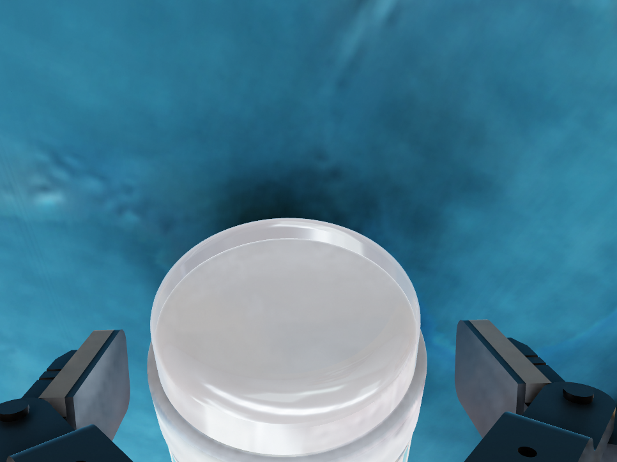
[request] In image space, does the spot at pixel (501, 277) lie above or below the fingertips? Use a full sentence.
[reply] In the picture, the spot at pixel (501, 277) is above the fingertips.
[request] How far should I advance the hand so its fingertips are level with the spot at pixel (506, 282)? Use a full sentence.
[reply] The remaining forward travel before the fingers are even with the spot at pixel (506, 282) is 3.5 cm.
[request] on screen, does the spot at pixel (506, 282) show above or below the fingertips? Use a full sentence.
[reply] In the photo, the spot at pixel (506, 282) is above the fingertips.
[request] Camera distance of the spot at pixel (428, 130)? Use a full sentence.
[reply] From the look of it, the spot at pixel (428, 130) is 15.2 cm from the camera.
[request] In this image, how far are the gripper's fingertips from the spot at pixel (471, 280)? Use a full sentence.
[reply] The spot at pixel (471, 280) is located 6.9 cm from the end effector's fingertips.
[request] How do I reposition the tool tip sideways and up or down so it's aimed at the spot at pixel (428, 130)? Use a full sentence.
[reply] To face the spot at pixel (428, 130) head-on, the hand should translate 3.7 cm to the right and 5.8 cm up.
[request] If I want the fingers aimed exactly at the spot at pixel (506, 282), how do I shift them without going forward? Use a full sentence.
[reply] The lateral and vertical move bringing the gripper in line with the spot at pixel (506, 282) is 7.2 cm to the right and 0.8 cm up.
